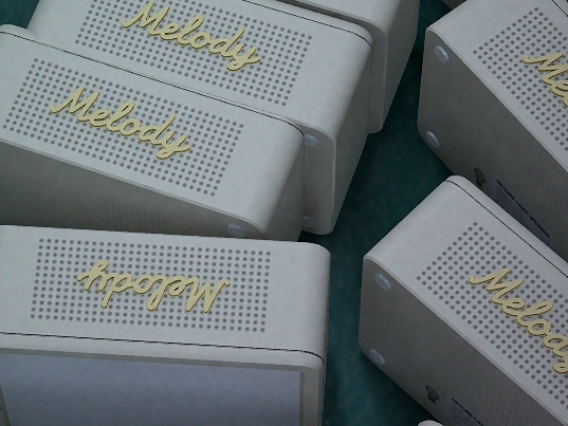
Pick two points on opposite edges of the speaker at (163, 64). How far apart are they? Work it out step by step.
True size ~ 15.4 cm
Opposite edges: (32, 15), (365, 140)
Size in pixels = sqrt((365 - 32)**2 + (140 - 15)**2) = 356 px
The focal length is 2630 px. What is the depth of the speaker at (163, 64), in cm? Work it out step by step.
Depth = focal length * true size / size in pixels = 2630 * 15.4 / 356 = 113.8 cm
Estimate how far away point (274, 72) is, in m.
1.087
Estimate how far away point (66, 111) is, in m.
1.080
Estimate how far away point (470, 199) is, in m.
1.058
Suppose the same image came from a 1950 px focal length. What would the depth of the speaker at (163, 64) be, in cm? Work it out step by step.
Depth = focal length * true size / size in pixels = 1950 * 15.4 / 356 = 84.4 cm
